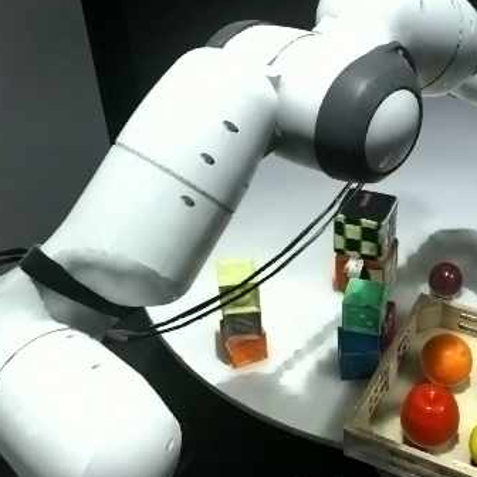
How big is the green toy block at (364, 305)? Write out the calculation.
Real size ≈ 7.5 cm
Opposite edges: (360, 332), (368, 279)
Apparent size = √((368 - 360)² + (332 - 279)²) = 54 px
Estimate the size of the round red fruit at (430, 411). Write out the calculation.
Real size ≈ 8.0 cm
Opposite edges: (430, 383), (430, 448)
Apparent size = 448 - 383 = 65 px
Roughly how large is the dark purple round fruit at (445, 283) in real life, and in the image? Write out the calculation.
Real size ≈ 5.4 cm
Opposite edges: (445, 262), (445, 297)
Apparent size = 297 - 262 = 35 px
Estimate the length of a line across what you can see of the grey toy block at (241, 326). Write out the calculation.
Real size ≈ 5.1 cm
Opposite edges: (224, 328), (260, 324)
Apparent size = √((260 - 224)² + (328 - 324)²) = 36 px
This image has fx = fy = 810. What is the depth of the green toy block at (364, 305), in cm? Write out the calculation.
Distance = focal length · real size / apparent size = 810 · 7.5 / 54 = 112.5 cm
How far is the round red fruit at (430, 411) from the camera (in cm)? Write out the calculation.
Distance = focal length · real size / apparent size = 810 · 8.0 / 65 = 99.7 cm
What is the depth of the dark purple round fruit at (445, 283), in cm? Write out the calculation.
Distance = focal length · real size / apparent size = 810 · 5.4 / 35 = 125.0 cm
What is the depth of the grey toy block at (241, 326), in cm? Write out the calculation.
Distance = focal length · real size / apparent size = 810 · 5.1 / 36 = 114.8 cm
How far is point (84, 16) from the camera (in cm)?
212.7
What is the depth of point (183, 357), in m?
1.209
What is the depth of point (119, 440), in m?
0.541
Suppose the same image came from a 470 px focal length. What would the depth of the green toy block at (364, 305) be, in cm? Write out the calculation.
Distance = focal length · real size / apparent size = 470 · 7.5 / 54 = 65.3 cm
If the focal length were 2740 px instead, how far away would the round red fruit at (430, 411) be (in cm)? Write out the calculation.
Distance = focal length · real size / apparent size = 2740 · 8.0 / 65 = 337.2 cm
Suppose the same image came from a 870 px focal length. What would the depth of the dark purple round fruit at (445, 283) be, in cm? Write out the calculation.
Distance = focal length · real size / apparent size = 870 · 5.4 / 35 = 134.2 cm
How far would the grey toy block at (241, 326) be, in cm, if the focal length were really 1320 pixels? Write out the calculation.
Distance = focal length · real size / apparent size = 1320 · 5.1 / 36 = 187.0 cm
